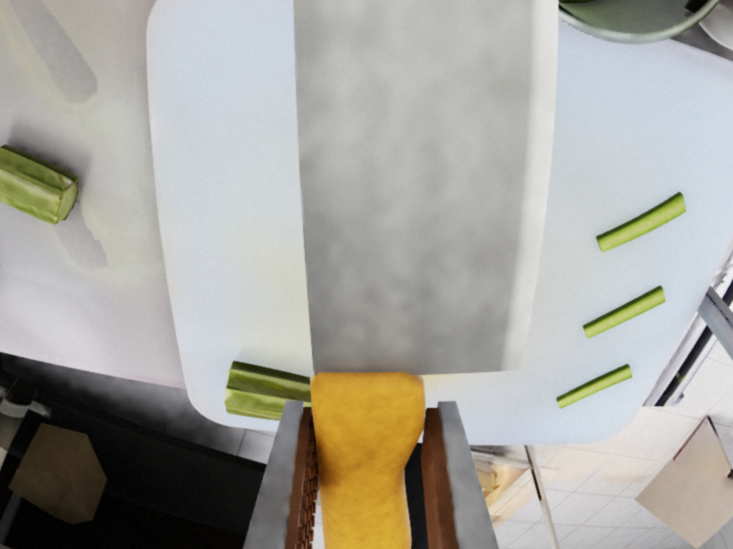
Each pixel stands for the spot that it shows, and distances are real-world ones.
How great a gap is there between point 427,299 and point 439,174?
2.5 centimetres

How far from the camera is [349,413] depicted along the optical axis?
0.340ft

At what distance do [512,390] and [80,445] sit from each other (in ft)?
4.972

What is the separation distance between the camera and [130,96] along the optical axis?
27.6 centimetres

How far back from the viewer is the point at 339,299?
9.8 cm

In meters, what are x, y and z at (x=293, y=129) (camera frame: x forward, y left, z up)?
(0.261, 0.039, 0.078)

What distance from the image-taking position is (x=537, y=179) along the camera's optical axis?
0.284ft

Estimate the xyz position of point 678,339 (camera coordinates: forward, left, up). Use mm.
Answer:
(350, -251, -53)

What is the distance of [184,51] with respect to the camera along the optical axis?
234 mm

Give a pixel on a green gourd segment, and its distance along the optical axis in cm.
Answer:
(53, 201), 28.2 cm

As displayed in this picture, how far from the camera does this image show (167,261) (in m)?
0.310

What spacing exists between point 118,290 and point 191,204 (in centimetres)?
12.7

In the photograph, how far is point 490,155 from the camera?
0.084m

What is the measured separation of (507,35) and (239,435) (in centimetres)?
189.3

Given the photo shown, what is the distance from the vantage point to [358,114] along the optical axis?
3.18 inches

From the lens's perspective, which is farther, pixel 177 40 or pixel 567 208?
pixel 567 208

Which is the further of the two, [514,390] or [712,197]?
[514,390]

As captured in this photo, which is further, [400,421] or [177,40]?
[177,40]
